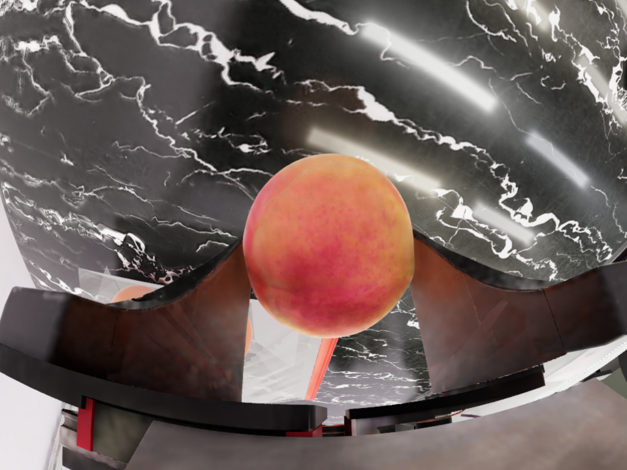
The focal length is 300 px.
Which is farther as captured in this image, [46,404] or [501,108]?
[46,404]

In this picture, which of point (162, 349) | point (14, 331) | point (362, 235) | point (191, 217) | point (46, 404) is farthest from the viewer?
point (46, 404)

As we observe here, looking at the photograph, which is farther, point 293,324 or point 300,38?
point 300,38

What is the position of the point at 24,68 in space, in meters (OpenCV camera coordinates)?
(-0.228, -0.126, 0.133)

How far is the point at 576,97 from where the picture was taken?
141 millimetres

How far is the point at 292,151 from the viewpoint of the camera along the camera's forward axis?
0.189 meters

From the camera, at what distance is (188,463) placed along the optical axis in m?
0.021

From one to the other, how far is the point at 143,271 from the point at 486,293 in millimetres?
304

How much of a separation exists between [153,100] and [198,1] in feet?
0.229

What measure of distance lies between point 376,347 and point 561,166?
0.292m

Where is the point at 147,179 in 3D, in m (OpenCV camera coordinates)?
(-0.127, -0.041, 0.205)

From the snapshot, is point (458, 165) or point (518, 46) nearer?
point (518, 46)

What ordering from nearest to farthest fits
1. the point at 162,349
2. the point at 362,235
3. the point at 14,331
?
the point at 14,331
the point at 162,349
the point at 362,235

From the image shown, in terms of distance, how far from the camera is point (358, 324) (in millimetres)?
112

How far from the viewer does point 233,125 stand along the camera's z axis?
17.7 centimetres

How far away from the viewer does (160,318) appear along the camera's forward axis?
6.6 cm

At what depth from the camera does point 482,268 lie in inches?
3.42

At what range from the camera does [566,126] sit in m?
0.157

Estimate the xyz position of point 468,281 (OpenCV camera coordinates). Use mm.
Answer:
(46, 14, 82)

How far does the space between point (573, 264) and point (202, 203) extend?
1.262 feet

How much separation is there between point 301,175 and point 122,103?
0.151 meters

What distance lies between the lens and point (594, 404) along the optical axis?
0.020 metres

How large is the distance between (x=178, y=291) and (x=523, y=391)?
0.345 feet
